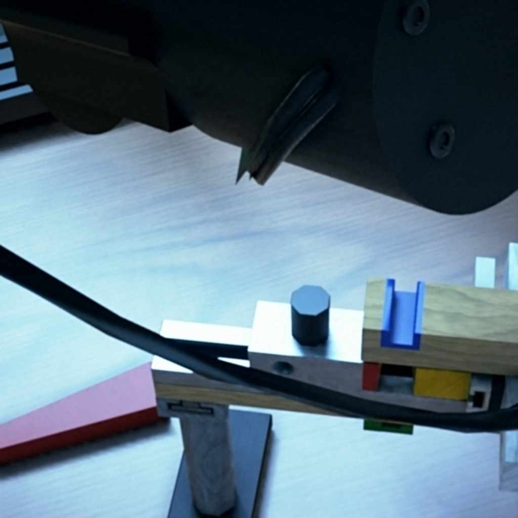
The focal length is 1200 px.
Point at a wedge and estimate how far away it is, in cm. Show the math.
Position in the image: (41, 429)
Endpoints: (69, 395), (85, 441)
Apparent span = √((85 - 69)² + (441 - 395)²) = 49 px
True span ≈ 2.4 cm
Distance = focal length × true span / apparent span = 1200 × 2.4 / 49 = 58.8 cm
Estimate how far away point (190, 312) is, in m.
0.657
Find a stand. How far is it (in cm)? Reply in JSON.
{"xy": [208, 489], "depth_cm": 54.5}
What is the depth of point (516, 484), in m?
0.419
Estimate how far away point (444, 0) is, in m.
0.188
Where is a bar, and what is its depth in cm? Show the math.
Position in the image: (470, 339)
Endpoints: (438, 368), (445, 283)
Apparent span = √((445 - 438)² + (368 - 283)²) = 85 px
True span ≈ 3.1 cm
Distance = focal length × true span / apparent span = 1200 × 3.1 / 85 = 43.8 cm
